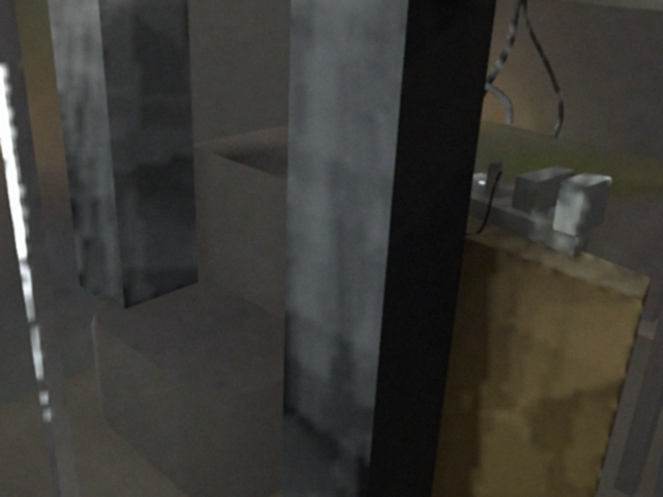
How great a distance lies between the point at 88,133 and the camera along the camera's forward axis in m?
1.01

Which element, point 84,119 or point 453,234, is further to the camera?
point 84,119

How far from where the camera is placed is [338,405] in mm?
785

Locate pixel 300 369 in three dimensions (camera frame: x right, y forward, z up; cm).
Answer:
(-3.6, 81.5, -14.1)

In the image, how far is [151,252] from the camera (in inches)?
42.93

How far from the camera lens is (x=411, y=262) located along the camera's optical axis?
70.9 cm

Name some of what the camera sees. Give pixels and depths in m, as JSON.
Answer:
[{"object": "cord", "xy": [492, 78], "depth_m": 0.881}]

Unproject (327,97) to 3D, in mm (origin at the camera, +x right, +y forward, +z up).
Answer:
(-3, 670, 144)

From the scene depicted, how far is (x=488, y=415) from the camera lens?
0.86 meters

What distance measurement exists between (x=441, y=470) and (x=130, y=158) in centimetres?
61.7

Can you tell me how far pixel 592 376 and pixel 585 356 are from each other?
0.073 feet

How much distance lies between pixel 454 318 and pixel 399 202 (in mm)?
215

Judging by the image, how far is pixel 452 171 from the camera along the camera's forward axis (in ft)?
2.33

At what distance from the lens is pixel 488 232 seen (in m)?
0.83

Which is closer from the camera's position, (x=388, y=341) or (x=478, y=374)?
(x=388, y=341)

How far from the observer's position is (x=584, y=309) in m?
0.73

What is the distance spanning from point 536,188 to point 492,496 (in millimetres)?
394

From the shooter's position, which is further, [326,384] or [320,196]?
[326,384]
